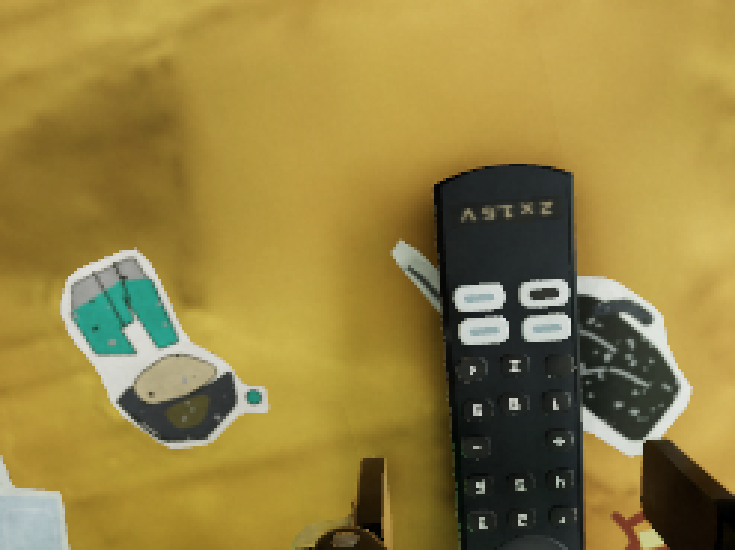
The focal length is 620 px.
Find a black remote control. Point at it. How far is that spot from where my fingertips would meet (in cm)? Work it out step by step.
Where the fingertips would meet: at (511, 473), depth ≈ 16.7 cm
Black remote control: at (480, 215), depth ≈ 15.8 cm
Forward = object depth - fingertip depth = 15.8 - 16.7 = -0.9 cm
Right of the fingertips ≈ -0.9 cm
Down from the fingertips ≈ -6.7 cm
Distance = √(forward² + right² + down²) = √((-0.9)² + (-0.9)² + (-6.7)²) = 6.8 cm
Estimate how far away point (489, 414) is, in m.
0.17
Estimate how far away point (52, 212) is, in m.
0.17
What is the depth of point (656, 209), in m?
0.17
